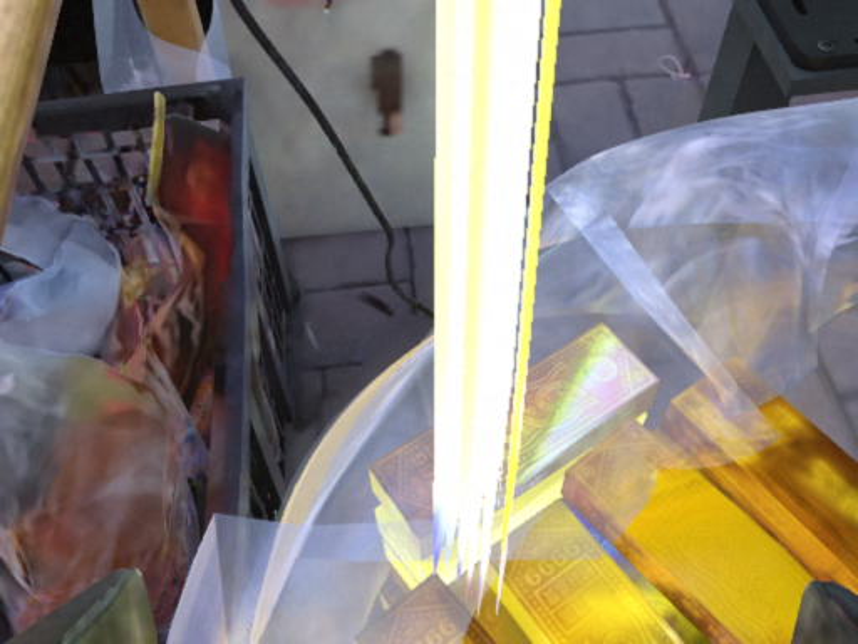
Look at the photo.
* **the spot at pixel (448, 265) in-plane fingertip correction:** left 0.4 cm, up 0.2 cm
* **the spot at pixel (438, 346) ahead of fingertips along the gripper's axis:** 8.9 cm
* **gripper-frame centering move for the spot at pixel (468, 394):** right 0.1 cm, down 2.6 cm
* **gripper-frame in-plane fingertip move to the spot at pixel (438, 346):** left 0.6 cm, down 1.3 cm
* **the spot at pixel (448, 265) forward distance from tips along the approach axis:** 9.6 cm
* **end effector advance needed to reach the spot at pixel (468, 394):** 9.1 cm
